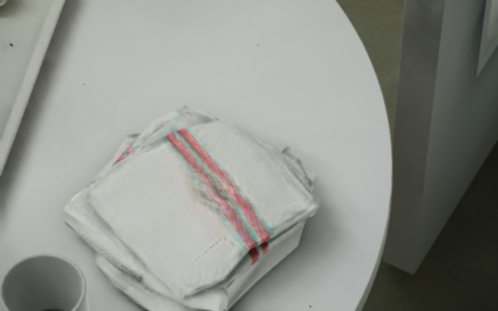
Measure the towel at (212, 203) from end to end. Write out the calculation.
Actual span ~ 16.9 cm
Endpoints: (154, 134), (259, 258)
Span in the image = sqrt((259 - 154)**2 + (258 - 134)**2) = 162 px
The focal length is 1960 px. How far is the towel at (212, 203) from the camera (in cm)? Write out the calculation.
Distance = focal length * actual span / span in the image = 1960 * 16.9 / 162 = 204.5 cm
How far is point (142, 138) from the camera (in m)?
1.987
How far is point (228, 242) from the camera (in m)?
1.896
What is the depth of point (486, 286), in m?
2.815
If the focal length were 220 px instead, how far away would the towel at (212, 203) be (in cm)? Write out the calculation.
Distance = focal length * actual span / span in the image = 220 * 16.9 / 162 = 23.0 cm
